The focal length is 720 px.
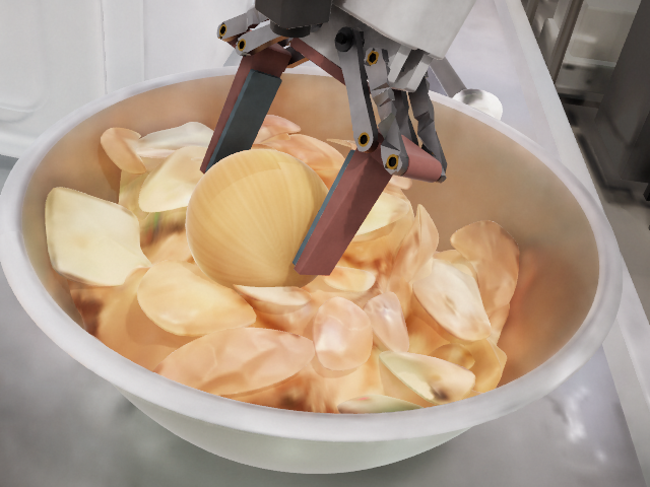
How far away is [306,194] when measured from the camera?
33.2 centimetres

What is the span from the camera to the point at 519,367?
38.1 centimetres

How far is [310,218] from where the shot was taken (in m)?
0.330

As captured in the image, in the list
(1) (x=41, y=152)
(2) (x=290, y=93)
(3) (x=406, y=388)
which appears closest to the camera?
(3) (x=406, y=388)

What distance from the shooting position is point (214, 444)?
1.027 ft

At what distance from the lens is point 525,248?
439 mm

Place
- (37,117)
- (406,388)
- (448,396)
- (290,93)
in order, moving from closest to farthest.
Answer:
1. (448,396)
2. (406,388)
3. (290,93)
4. (37,117)

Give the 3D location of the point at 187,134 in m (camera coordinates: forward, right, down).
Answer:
(0.463, -0.088, -0.070)

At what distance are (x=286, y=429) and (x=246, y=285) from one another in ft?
0.304

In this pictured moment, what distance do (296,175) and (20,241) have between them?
4.99 inches

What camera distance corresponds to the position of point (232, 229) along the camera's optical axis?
32.3cm

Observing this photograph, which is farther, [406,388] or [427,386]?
[406,388]

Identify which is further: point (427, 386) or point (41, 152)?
point (41, 152)

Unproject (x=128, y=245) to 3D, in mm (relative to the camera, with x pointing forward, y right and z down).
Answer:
(395, -107, 1)

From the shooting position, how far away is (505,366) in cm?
39.8

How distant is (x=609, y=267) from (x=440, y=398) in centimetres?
11.4

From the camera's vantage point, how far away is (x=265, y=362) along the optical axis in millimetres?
308

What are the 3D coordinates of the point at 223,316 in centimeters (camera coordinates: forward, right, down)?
(32.5, -4.5, 3.3)

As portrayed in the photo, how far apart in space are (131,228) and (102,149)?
6.0 cm

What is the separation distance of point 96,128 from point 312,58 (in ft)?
0.545

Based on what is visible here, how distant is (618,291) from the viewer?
0.342m

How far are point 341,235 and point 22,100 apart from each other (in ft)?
1.054
